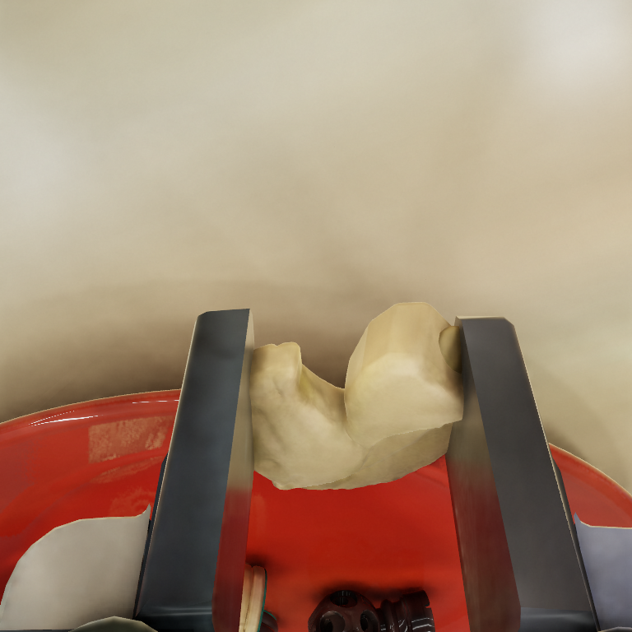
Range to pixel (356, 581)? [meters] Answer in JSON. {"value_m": 0.261}
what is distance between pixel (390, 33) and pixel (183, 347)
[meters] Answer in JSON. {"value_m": 0.092}
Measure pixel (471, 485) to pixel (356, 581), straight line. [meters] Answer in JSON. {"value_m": 0.199}
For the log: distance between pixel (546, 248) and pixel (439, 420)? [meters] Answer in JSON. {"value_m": 0.088}
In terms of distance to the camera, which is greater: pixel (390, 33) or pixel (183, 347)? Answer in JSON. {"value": "pixel (183, 347)"}
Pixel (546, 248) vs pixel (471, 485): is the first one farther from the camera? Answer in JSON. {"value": true}
